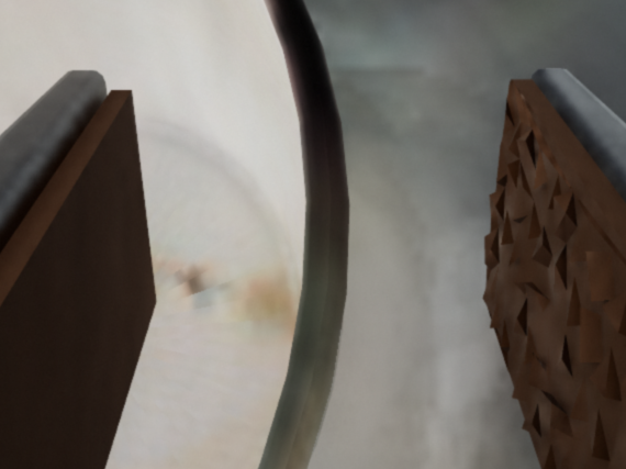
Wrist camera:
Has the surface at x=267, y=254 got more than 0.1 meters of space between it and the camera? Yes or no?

Yes

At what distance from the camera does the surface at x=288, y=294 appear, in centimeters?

16.3 centimeters

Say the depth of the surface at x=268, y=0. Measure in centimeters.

9.3 centimeters

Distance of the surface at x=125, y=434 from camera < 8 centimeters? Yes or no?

No

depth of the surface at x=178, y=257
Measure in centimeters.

17.2 centimeters

